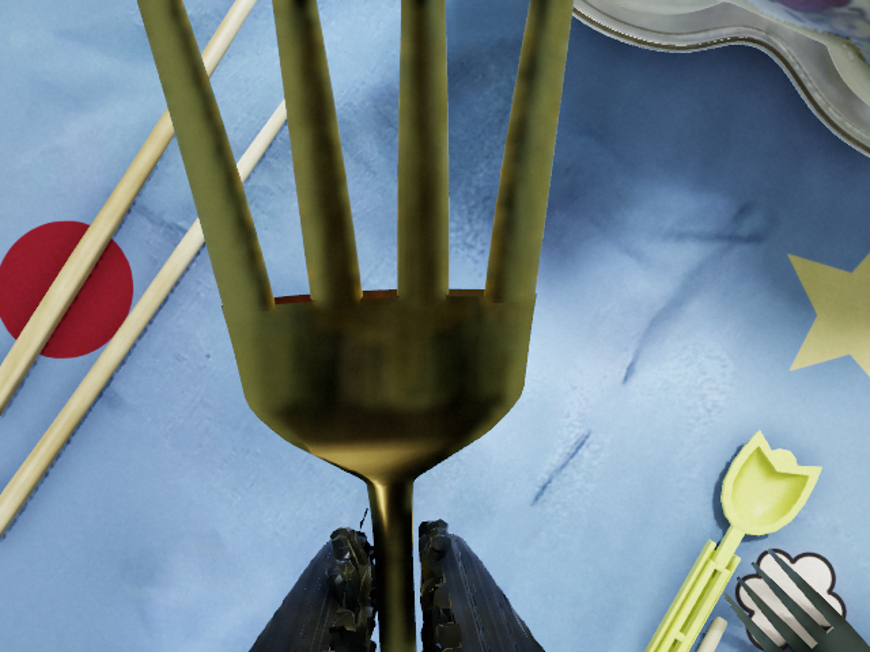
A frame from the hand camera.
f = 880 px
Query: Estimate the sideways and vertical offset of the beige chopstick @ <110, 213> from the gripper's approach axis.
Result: 8.7 cm to the left, 2.4 cm down
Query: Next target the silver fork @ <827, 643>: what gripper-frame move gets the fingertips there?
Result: 12.7 cm to the right, 13.6 cm down, 10.9 cm forward
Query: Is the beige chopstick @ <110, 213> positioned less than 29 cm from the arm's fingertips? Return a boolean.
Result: True
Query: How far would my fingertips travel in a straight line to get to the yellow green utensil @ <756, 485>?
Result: 19.7 cm
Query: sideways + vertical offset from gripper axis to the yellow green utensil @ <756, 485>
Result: 10.8 cm to the right, 9.6 cm down
